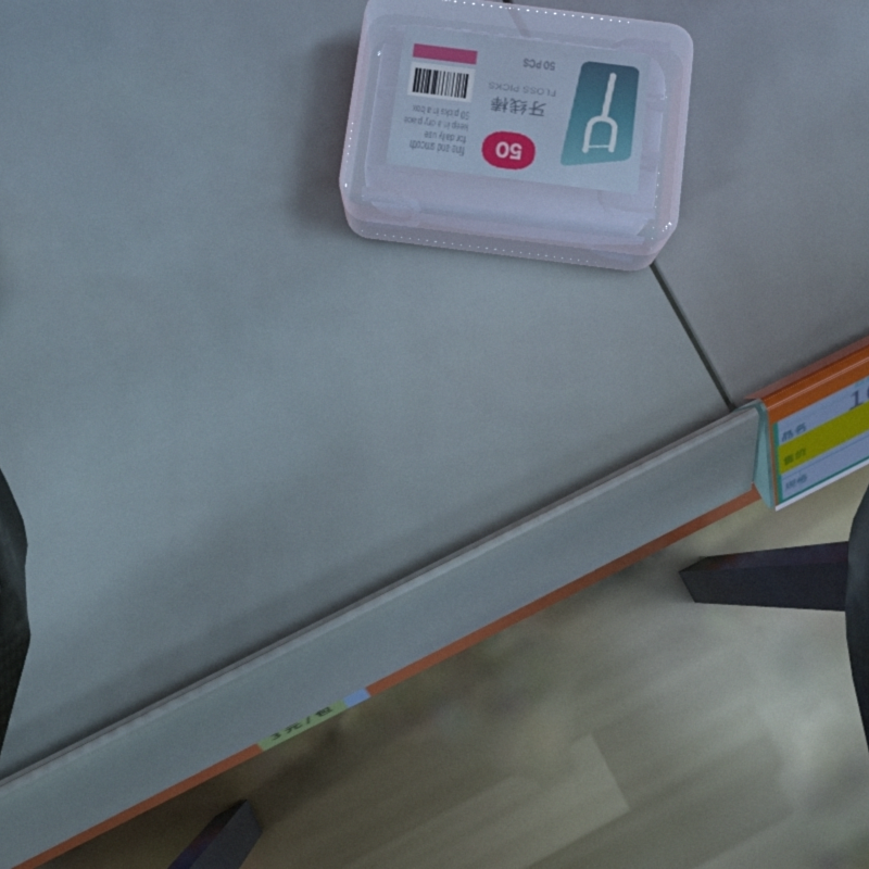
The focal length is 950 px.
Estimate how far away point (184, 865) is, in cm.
87.1
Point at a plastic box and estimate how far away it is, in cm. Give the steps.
Pixel: (524, 92)
Edges: (350, 109), (684, 151)
Size in the image = sqrt((684 - 350)^2 + (151 - 109)^2) = 337 px
Physical size ≈ 8.0 cm
Distance from the camera = focal length * physical size / size in the image = 950 * 8.0 / 337 = 22.6 cm
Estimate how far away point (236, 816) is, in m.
1.04
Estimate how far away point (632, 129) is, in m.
0.23
